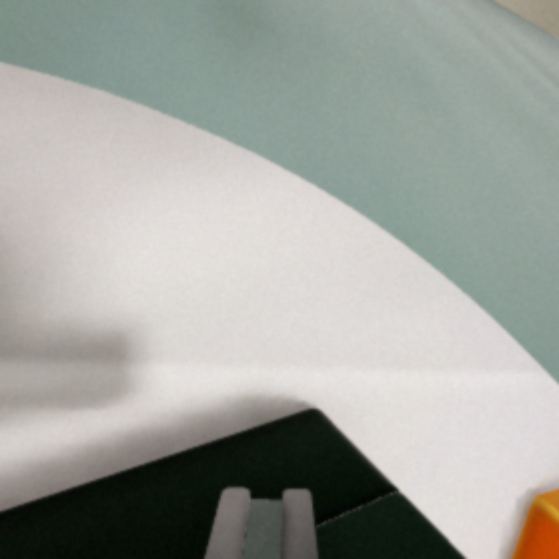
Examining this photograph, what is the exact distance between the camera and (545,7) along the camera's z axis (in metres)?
1.104

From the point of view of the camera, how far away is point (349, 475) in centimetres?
11.9

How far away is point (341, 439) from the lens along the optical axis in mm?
131

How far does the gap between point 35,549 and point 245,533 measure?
0.057 meters

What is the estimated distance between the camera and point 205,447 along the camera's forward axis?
0.130m

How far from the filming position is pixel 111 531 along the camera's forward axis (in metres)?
0.106

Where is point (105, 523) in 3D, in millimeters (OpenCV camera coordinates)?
(-37, 52, 108)

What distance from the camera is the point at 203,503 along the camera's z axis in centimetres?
11.2

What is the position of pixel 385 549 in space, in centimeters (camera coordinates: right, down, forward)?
(2.1, 5.4, 9.9)

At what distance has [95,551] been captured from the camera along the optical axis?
0.101m

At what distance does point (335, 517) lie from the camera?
10.8cm

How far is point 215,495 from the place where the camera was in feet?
0.374

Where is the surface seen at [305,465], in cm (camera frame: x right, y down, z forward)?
(0.7, 4.6, 12.2)
